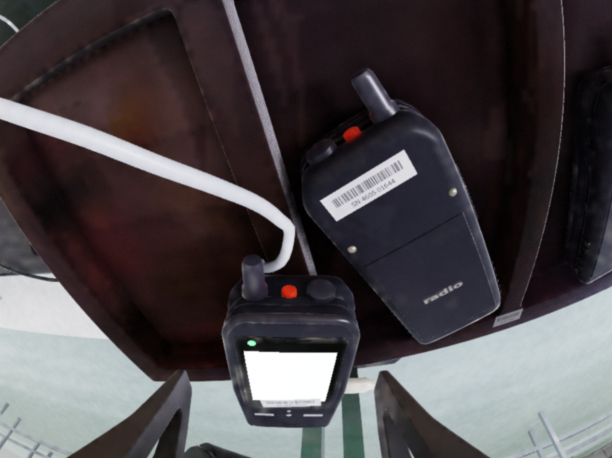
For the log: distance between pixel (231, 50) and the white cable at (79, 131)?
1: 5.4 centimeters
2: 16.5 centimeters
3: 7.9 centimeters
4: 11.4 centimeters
1
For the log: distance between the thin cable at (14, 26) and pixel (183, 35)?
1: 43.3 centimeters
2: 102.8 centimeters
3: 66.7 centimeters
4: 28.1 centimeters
4
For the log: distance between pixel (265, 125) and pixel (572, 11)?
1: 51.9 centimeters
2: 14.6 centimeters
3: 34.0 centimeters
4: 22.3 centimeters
2
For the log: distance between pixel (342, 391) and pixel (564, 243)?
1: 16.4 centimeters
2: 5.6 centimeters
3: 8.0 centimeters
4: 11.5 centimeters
1
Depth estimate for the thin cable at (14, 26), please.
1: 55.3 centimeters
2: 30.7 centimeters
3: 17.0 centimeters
3
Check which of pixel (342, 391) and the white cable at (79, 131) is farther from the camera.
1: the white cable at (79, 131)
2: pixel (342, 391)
2
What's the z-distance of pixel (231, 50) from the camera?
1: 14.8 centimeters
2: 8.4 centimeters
2
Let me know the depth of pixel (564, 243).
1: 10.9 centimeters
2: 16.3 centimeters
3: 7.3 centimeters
2
